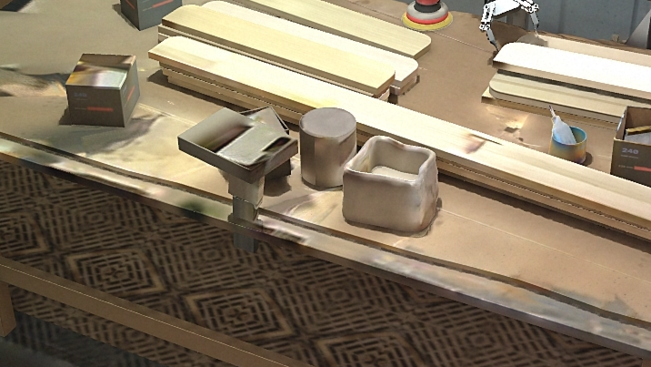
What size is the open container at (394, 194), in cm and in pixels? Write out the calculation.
Physical size ~ 17.9 cm
Opposite edges: (382, 226), (399, 141)
Size in pixels = sqrt((399 - 382)**2 + (226 - 141)**2) = 87 px
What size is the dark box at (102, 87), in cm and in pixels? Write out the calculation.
Physical size ~ 17.4 cm
Opposite edges: (101, 126), (104, 53)
Size in pixels = sqrt((104 - 101)**2 + (126 - 53)**2) = 73 px
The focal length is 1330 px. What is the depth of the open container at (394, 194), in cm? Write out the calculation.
Distance = focal length * physical size / size in pixels = 1330 * 17.9 / 87 = 273.6 cm
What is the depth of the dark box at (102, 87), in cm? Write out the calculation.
Distance = focal length * physical size / size in pixels = 1330 * 17.4 / 73 = 317.0 cm
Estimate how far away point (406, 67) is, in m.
3.01
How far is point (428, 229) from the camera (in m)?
2.61
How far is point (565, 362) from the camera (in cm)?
335.9
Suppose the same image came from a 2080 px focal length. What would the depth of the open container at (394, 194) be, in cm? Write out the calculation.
Distance = focal length * physical size / size in pixels = 2080 * 17.9 / 87 = 428.0 cm
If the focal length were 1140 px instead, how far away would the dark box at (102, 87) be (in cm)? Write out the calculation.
Distance = focal length * physical size / size in pixels = 1140 * 17.4 / 73 = 271.7 cm
